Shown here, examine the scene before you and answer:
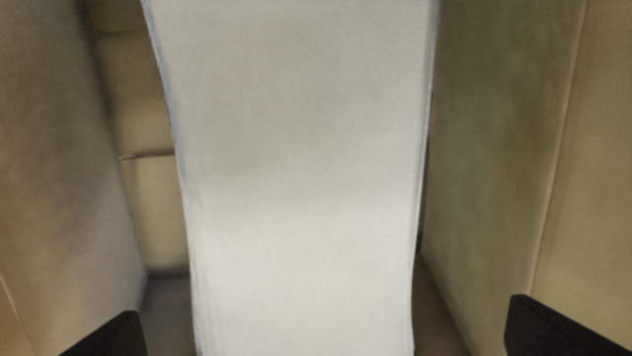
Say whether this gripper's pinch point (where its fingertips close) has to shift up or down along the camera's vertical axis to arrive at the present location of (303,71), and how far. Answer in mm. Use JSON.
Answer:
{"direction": "up", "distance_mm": 65}

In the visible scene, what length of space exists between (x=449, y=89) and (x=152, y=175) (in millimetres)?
143

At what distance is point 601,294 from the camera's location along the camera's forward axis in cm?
13.9

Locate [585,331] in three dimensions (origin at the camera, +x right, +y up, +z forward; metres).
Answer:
(0.048, -0.027, 0.089)

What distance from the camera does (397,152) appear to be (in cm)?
16.9

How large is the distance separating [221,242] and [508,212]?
101 millimetres

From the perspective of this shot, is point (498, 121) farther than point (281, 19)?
Yes

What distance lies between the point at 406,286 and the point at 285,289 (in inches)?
1.80

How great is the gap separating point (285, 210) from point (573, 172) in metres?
0.090

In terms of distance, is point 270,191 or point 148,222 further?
point 148,222

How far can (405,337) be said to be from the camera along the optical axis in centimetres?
19.9

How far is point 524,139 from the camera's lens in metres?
0.159

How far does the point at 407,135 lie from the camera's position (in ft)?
0.546

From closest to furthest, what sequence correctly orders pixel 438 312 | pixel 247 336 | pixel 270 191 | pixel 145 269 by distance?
pixel 270 191 < pixel 247 336 < pixel 438 312 < pixel 145 269

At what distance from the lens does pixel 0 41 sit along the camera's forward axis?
14.2 centimetres

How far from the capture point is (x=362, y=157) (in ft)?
0.554

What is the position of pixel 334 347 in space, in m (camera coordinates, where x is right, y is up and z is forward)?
(0.007, -0.067, 0.200)

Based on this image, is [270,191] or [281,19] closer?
[281,19]

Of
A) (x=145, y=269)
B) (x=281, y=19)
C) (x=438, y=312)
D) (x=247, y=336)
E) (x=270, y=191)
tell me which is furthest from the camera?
(x=145, y=269)

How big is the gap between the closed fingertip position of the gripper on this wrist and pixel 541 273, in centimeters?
7.6

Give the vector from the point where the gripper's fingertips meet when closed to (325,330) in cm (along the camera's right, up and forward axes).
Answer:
(0.2, -2.7, 8.4)

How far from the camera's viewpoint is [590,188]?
0.432 feet

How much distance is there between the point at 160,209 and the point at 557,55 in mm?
190

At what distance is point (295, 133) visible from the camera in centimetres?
16.3

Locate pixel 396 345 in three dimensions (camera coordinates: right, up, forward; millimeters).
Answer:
(32, -66, 200)

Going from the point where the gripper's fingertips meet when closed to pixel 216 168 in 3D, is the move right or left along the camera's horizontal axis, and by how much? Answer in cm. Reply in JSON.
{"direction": "left", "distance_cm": 3.5}
